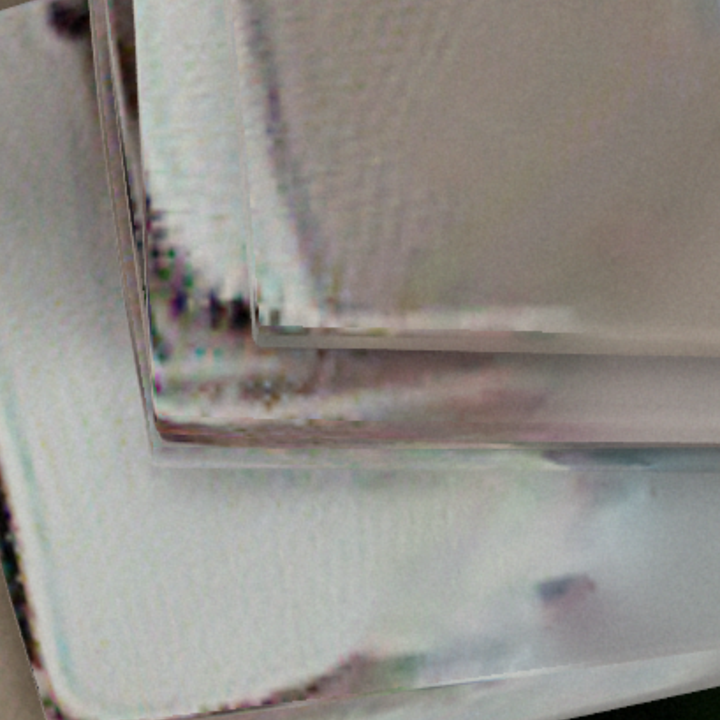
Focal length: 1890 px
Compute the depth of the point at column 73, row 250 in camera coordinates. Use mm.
402 millimetres
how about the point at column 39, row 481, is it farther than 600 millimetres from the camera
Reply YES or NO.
NO
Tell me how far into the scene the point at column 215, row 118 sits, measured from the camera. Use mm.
376 millimetres
